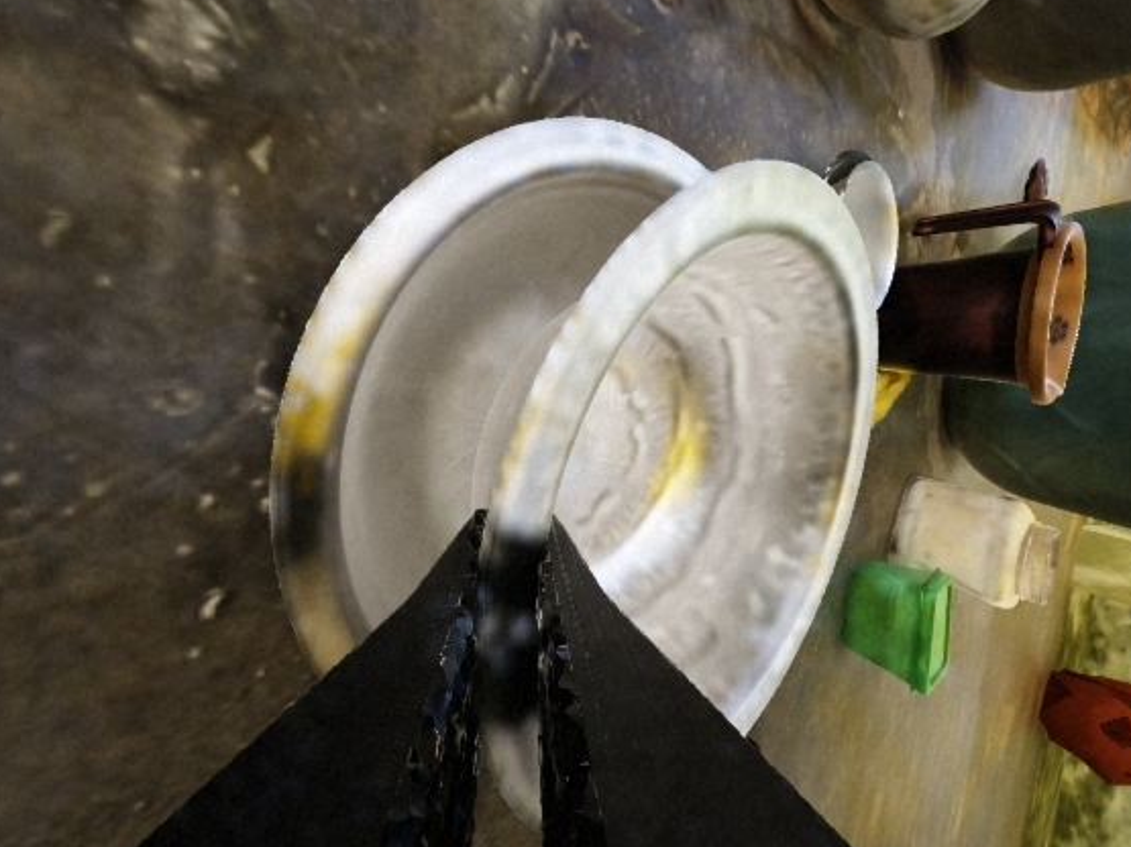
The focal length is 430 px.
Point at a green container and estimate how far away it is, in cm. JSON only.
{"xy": [895, 611], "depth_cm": 44.0}
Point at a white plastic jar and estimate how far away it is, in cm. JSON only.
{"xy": [1024, 556], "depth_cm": 45.4}
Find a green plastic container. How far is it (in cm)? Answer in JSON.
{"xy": [924, 683], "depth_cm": 42.0}
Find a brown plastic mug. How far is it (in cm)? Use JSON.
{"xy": [973, 324], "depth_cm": 35.3}
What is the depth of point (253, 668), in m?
0.162
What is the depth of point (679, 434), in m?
0.196
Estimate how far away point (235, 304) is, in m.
0.147
